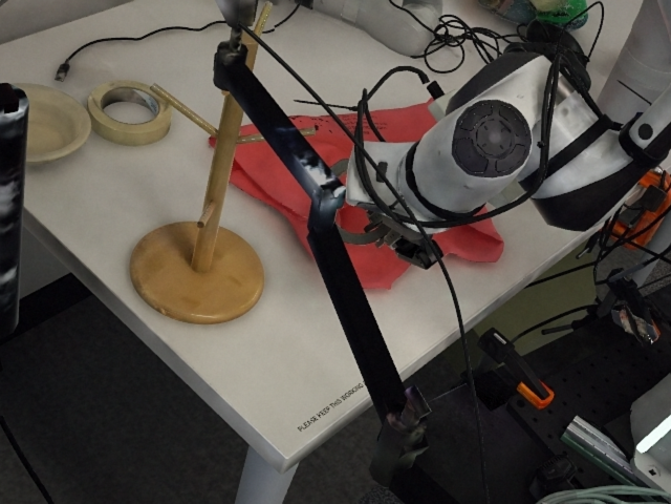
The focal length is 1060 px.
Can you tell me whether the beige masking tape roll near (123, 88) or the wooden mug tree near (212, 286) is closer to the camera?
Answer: the wooden mug tree
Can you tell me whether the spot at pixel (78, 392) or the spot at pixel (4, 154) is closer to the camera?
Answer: the spot at pixel (4, 154)
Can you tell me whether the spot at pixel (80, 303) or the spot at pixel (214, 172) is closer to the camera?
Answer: the spot at pixel (214, 172)
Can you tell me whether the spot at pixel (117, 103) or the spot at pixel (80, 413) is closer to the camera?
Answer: the spot at pixel (117, 103)
